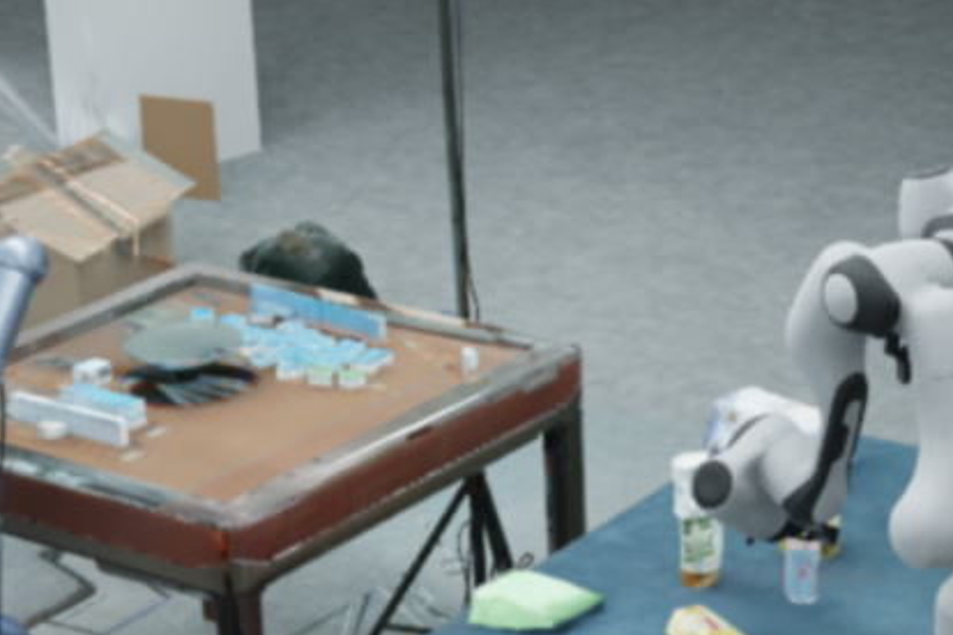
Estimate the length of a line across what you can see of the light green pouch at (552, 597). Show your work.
Physical size ≈ 17.4 cm
Edge pixels: (479, 584), (593, 605)
Size in the image = sqrt((593 - 479)^2 + (605 - 584)^2) = 116 px
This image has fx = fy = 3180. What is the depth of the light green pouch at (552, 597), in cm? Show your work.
Distance from the camera = focal length * physical size / size in the image = 3180 * 17.4 / 116 = 477.0 cm
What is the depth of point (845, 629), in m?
4.68
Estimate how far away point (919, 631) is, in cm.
466.5
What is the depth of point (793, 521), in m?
4.46
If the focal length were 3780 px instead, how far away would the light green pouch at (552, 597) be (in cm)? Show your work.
Distance from the camera = focal length * physical size / size in the image = 3780 * 17.4 / 116 = 567.0 cm
